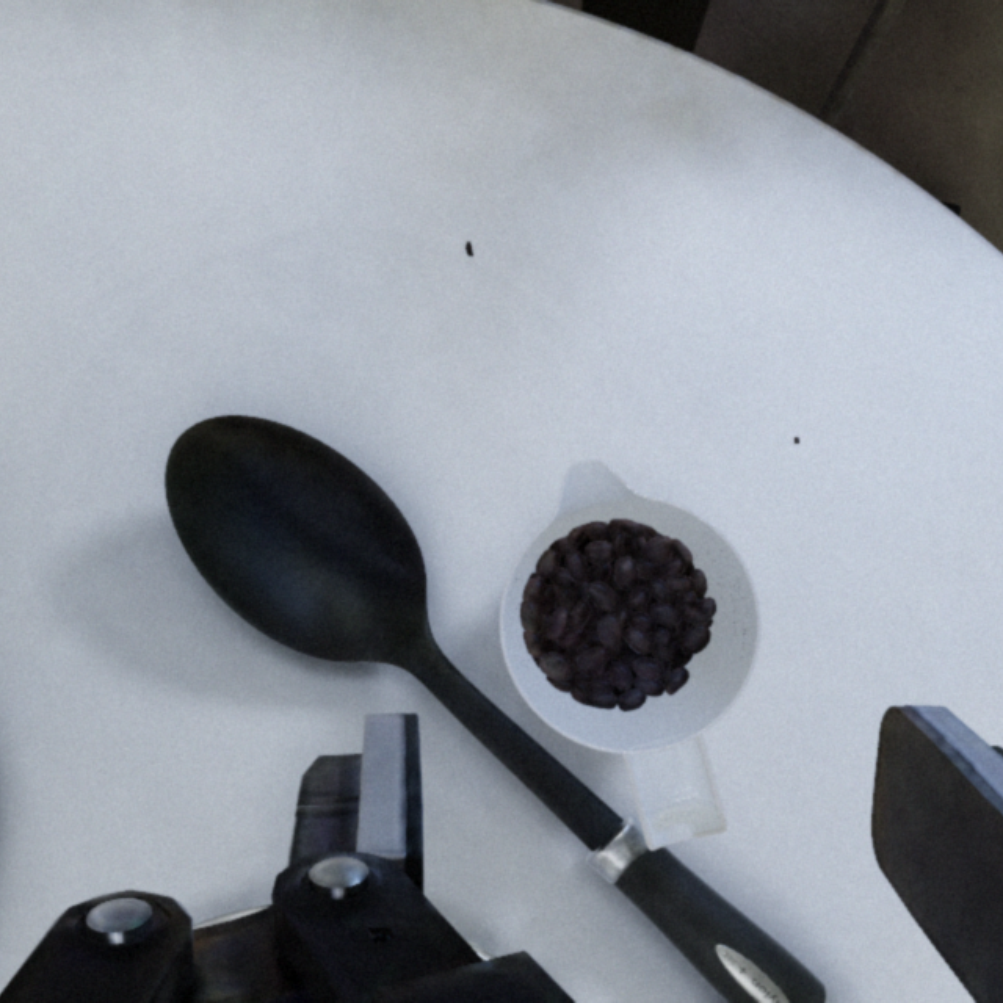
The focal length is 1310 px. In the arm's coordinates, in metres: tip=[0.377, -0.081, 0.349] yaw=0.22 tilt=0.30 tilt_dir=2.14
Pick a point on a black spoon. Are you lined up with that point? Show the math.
Black spoon: at (317, 525)
Where the gripper would land: (569, 624)
Gap right in the picture ≈ -0.095 m
Gap up in the picture ≈ 0.037 m
Picture right, in the arm's axes = (cos(yaw), sin(yaw)) = (cos(0.22), sin(0.22)) = (0.976, 0.218)
Picture up, in the arm's axes = (-sin(yaw), cos(yaw)) = (-0.218, 0.976)
Move = gap right * picture right + gap up * picture up = -0.095 * (0.976, 0.218) + 0.037 * (-0.218, 0.976) = (-0.101, 0.015) m
Target = tip + move = (0.377, -0.081) + (-0.101, 0.015) = (0.276, -0.066) m
Length of the move = sqrt((-0.101)^2 + 0.015^2) = 0.102 m
Lined up (within 0.02 m)? 0.102 >= 0.02, so no
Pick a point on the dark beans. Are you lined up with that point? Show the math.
Dark beans: at (649, 566)
Where the gripper would land: (569, 624)
Gap right in the picture ≈ 0.029 m
Gap up in the picture ≈ 0.021 m
Picture right, in the arm's axes = (cos(yaw), sin(yaw)) = (cos(0.22), sin(0.22)) = (0.976, 0.218)
Picture up, in the arm's axes = (-sin(yaw), cos(yaw)) = (-0.218, 0.976)
Move = gap right * picture right + gap up * picture up = 0.029 * (0.976, 0.218) + 0.021 * (-0.218, 0.976) = (0.024, 0.027) m
Target = tip + move = (0.377, -0.081) + (0.024, 0.027) = (0.401, -0.054) m
Length of the move = sqrt(0.024^2 + 0.027^2) = 0.036 m
Lined up (within 0.02 m)? 0.036 >= 0.02, so no
